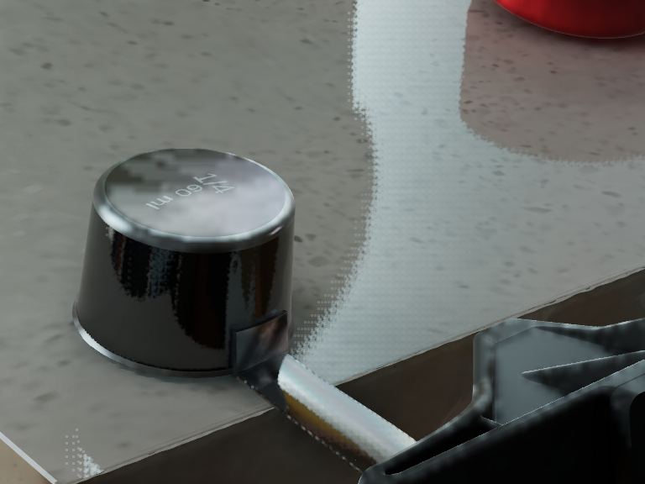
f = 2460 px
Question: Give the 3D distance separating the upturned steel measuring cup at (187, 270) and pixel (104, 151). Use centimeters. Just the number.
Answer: 11.4

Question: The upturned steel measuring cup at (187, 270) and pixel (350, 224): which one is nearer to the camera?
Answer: upturned steel measuring cup at (187, 270)

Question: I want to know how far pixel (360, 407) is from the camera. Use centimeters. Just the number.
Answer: 56.0

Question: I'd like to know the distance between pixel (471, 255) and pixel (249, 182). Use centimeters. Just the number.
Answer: 7.9

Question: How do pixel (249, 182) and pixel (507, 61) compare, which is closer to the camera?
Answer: pixel (249, 182)

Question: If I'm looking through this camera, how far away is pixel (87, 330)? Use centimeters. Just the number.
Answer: 57.4

